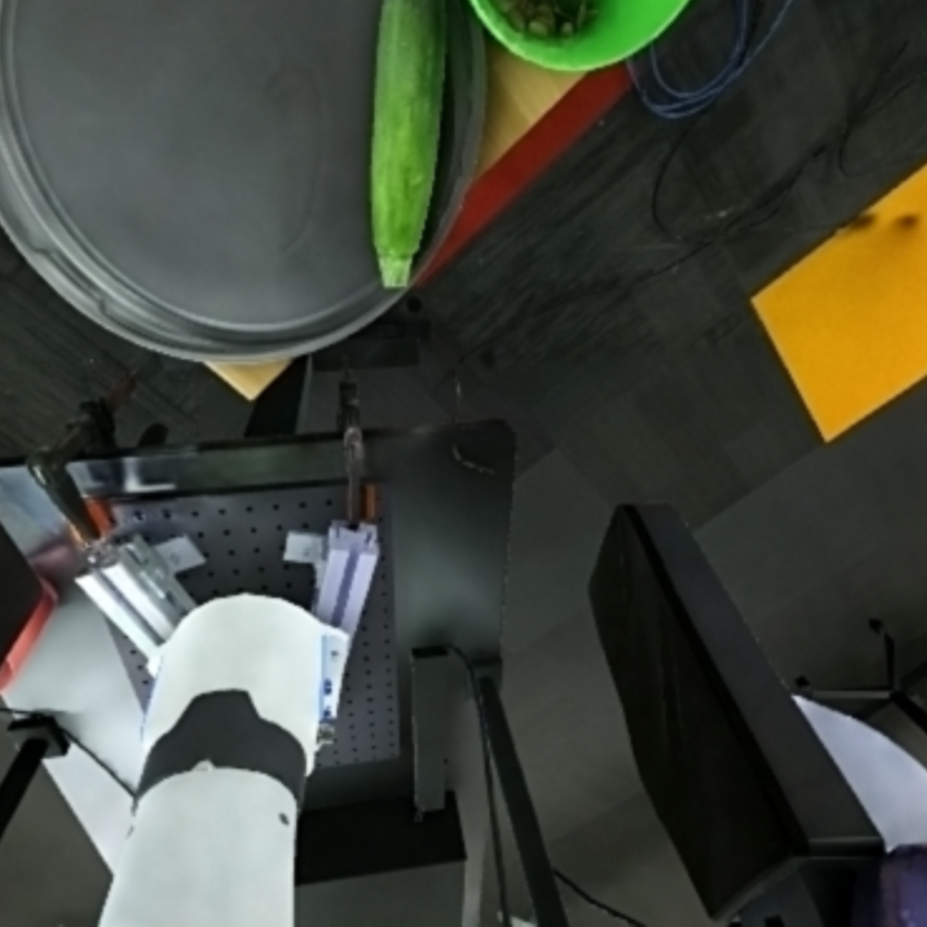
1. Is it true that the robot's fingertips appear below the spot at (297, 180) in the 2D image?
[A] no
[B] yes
[B]
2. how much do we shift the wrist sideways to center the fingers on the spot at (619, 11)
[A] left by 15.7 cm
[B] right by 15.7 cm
[B]
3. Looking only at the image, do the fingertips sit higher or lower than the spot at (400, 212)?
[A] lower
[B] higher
[A]
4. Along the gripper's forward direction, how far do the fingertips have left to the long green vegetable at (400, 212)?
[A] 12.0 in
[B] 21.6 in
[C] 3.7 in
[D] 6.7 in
[A]
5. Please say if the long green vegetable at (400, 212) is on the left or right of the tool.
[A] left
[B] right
[B]
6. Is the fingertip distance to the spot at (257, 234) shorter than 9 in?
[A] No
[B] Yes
[A]
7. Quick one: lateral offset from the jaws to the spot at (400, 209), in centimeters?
Right by 1.4 cm
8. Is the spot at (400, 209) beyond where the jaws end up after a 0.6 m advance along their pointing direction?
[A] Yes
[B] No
[B]
